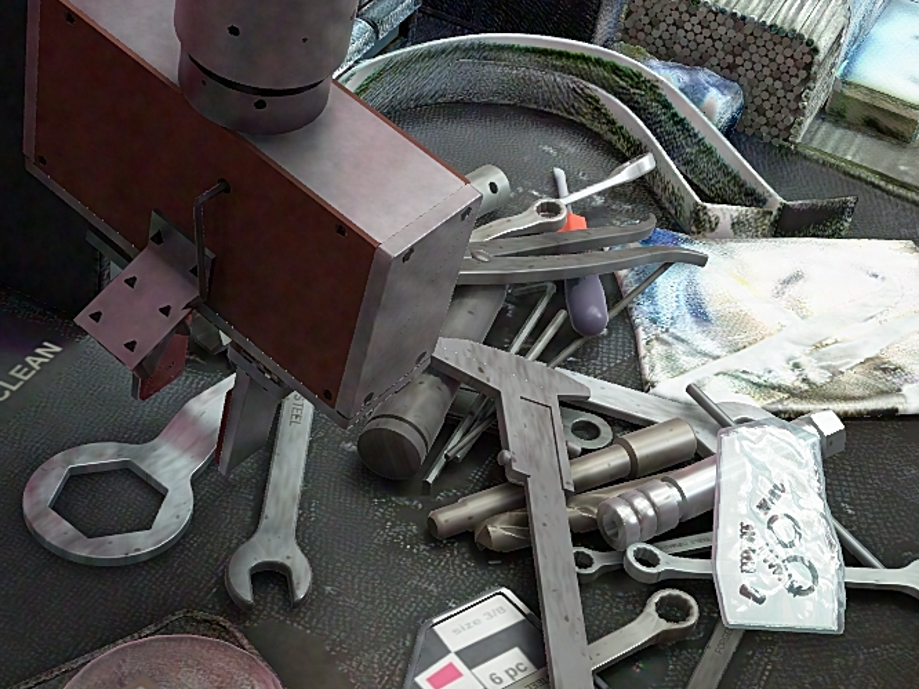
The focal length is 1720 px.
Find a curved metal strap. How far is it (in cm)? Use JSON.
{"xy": [607, 87], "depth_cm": 89.9}
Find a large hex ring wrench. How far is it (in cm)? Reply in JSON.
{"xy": [167, 450], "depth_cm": 65.5}
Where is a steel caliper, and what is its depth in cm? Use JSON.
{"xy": [531, 464], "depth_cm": 65.7}
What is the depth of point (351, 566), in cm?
63.2
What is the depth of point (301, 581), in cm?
61.3
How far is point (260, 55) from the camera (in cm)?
48.5
